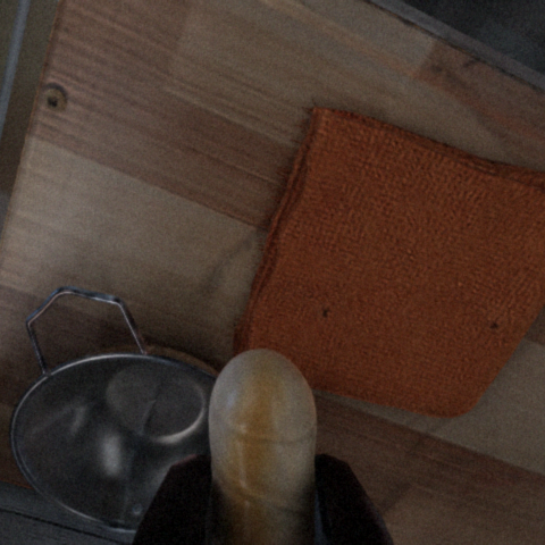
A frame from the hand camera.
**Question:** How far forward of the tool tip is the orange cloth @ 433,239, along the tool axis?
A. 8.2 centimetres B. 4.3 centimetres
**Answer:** B

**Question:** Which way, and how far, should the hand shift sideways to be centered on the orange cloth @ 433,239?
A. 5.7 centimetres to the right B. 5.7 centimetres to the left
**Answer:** A

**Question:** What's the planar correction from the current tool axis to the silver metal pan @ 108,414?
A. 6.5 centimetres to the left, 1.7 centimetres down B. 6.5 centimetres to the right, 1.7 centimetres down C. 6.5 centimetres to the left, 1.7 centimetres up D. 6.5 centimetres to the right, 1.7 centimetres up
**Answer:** A

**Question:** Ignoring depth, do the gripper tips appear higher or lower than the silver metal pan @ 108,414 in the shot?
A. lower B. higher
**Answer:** A

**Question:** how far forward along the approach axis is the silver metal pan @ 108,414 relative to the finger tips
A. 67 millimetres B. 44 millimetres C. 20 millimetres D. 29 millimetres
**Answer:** A

